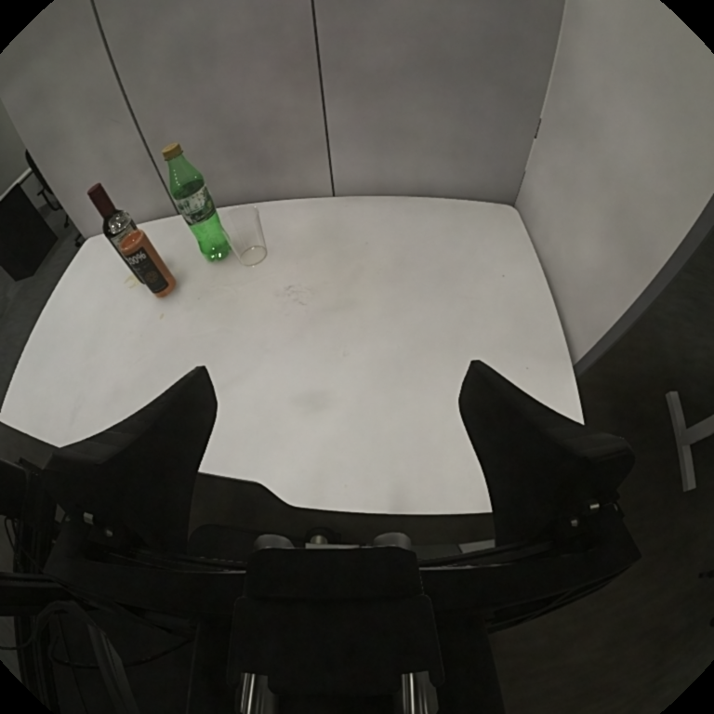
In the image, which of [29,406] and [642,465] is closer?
[29,406]

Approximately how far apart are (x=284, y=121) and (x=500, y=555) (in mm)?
665

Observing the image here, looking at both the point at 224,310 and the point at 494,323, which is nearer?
the point at 494,323

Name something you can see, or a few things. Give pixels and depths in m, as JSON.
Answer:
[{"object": "green plastic soda bottle", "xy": [195, 188], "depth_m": 0.426}, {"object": "orange juice bottle", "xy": [137, 248], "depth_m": 0.428}, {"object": "transparent cup", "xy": [246, 228], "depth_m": 0.467}]

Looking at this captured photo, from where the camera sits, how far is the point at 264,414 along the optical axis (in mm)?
411

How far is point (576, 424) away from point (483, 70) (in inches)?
23.66

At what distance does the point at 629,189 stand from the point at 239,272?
24.44 inches

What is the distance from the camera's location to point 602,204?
31.8 cm

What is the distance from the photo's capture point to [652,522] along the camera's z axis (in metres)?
0.825

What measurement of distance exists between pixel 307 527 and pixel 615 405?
1374mm

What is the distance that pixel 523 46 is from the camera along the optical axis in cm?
30.2

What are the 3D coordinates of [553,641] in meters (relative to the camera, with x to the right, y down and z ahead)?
(0.710, 1.026, 0.683)

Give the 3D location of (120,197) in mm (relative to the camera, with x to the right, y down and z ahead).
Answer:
(-609, -411, 603)

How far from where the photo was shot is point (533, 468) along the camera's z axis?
7.3 centimetres

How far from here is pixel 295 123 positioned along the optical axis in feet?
1.591

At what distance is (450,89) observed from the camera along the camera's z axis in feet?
1.338

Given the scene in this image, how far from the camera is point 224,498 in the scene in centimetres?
104.8

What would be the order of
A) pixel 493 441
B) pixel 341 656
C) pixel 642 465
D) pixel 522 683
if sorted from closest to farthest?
pixel 341 656 < pixel 493 441 < pixel 522 683 < pixel 642 465
